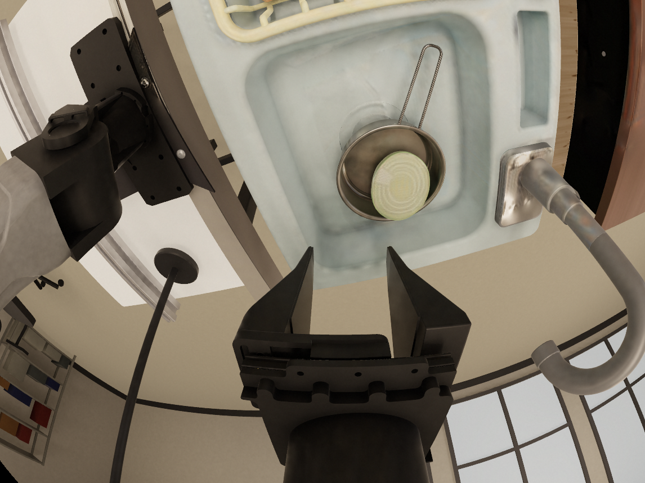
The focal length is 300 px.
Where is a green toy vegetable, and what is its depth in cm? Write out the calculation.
Pixel: (401, 177)
Edge pixels: (391, 219), (408, 152)
Apparent size = √((408 - 391)² + (219 - 152)²) = 69 px
Real size ≈ 6.3 cm
Depth = focal length · real size / apparent size = 300 · 6.3 / 69 = 27.4 cm
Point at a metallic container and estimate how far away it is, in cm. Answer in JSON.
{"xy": [348, 177], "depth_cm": 28.6}
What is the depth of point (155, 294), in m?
0.407
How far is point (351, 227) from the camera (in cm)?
32.4
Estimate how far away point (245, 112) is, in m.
0.185
